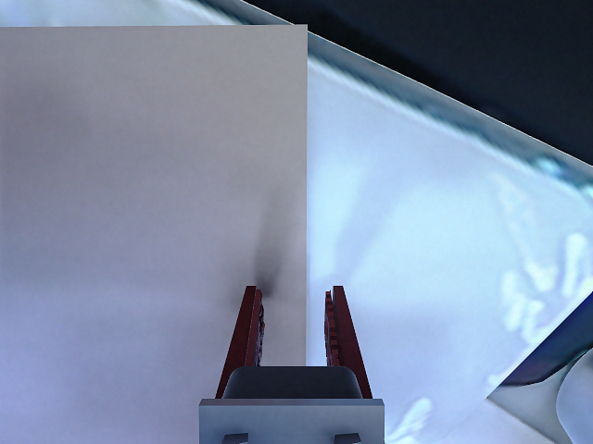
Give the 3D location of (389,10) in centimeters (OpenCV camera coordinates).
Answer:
(2.9, -6.6, 12.6)

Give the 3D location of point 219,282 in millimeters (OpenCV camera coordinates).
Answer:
(-32, 25, 169)

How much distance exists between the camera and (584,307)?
182 mm

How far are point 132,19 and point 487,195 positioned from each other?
0.442 feet

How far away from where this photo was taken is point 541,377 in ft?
0.660

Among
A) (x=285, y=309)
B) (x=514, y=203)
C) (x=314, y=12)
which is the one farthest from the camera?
(x=285, y=309)

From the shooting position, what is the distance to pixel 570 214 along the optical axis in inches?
5.96

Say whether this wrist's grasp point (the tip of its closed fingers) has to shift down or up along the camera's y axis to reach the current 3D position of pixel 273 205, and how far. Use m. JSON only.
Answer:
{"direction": "up", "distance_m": 0.041}

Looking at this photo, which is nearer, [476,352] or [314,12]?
[314,12]

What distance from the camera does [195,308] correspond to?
17.6 centimetres

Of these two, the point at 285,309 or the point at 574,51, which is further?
the point at 285,309

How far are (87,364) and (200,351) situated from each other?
55 mm

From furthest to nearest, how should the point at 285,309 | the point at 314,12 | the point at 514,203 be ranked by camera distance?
the point at 285,309, the point at 514,203, the point at 314,12

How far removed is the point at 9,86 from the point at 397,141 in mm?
130

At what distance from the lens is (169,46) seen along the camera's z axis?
0.127 m

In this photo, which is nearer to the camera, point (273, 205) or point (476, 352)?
point (273, 205)

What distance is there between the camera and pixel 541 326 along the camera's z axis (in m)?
0.178

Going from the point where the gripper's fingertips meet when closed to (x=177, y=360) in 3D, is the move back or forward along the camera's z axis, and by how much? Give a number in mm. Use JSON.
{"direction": "forward", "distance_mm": 28}

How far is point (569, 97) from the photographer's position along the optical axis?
5.51 inches

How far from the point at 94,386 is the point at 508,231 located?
0.201 meters

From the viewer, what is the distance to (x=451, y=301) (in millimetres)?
176

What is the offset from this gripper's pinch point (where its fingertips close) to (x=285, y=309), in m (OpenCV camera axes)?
(-0.004, 0.003, 0.013)

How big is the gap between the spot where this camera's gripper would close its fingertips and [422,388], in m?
0.088

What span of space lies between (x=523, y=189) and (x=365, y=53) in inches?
2.98

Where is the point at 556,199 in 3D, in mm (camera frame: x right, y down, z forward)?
(95, -8, 149)

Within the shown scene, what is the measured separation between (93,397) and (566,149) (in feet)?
0.776

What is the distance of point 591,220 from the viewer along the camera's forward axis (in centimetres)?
15.2
